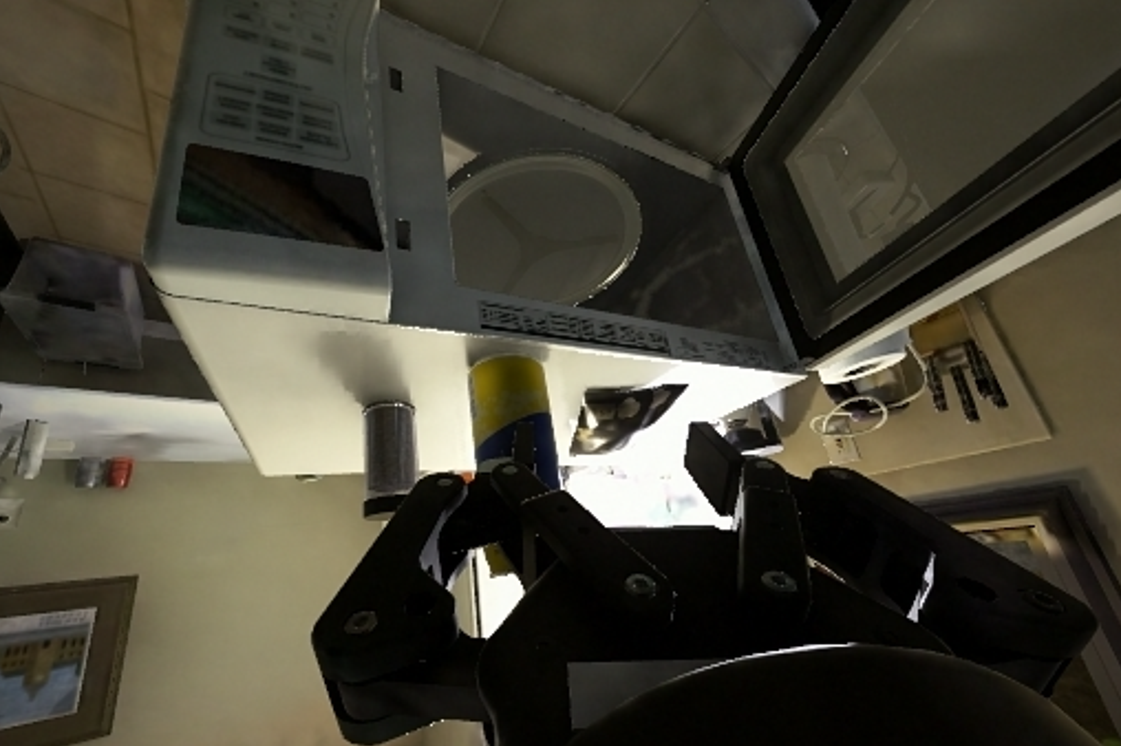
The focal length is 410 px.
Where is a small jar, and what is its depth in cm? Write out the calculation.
Location: (385, 433)
Endpoints: (389, 399), (392, 494)
Size in pixels = sqrt((392 - 389)^2 + (494 - 399)^2) = 95 px
Real size ≈ 7.6 cm
Depth = focal length * real size / size in pixels = 410 * 7.6 / 95 = 32.8 cm
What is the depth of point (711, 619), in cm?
7.5
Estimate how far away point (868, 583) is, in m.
0.11
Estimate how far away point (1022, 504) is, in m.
0.84
